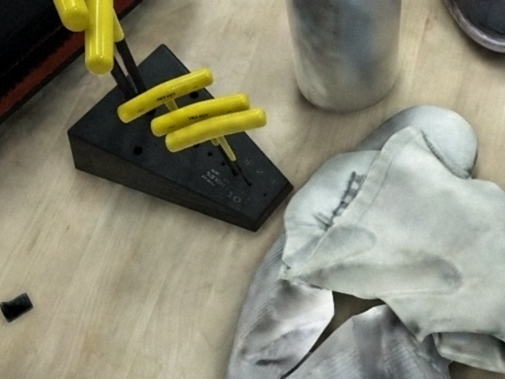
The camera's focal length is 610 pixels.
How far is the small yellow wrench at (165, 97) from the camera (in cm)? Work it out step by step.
Actual size ~ 7.9 cm
Edge pixels: (119, 116), (213, 78)
Size in the image = sqrt((213 - 119)**2 + (116 - 78)**2) = 101 px
Depth = focal length * actual size / size in the image = 610 * 7.9 / 101 = 47.7 cm
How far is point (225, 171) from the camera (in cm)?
54.4
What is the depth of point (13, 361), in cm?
50.4
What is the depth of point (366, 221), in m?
0.495
